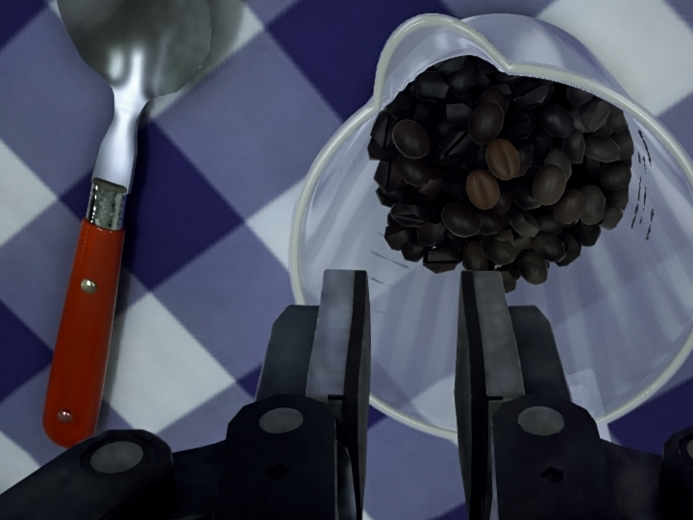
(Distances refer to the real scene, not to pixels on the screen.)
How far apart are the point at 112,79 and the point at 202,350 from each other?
0.302ft

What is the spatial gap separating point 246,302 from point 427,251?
3.13 inches

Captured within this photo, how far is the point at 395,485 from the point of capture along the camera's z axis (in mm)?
318

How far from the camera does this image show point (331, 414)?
108mm

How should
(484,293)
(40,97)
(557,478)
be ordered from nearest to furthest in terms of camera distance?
(557,478) < (484,293) < (40,97)

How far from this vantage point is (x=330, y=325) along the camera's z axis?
12.9 cm

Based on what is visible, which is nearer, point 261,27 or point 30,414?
point 261,27

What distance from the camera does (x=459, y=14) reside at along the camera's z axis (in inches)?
9.53

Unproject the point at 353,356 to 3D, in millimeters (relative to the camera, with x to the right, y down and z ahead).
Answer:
(1, 13, 122)

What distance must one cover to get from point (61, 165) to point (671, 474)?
0.23m

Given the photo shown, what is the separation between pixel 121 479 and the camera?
9.9cm

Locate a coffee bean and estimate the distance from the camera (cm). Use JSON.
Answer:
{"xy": [498, 161], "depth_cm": 21.2}

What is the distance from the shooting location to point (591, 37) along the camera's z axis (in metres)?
0.24

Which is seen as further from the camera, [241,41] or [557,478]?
[241,41]

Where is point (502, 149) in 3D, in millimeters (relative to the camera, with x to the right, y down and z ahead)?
(36, -26, 213)

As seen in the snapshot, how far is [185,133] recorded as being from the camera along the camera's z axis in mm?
270

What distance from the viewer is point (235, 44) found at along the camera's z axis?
25.6 centimetres

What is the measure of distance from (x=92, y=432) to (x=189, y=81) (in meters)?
0.13
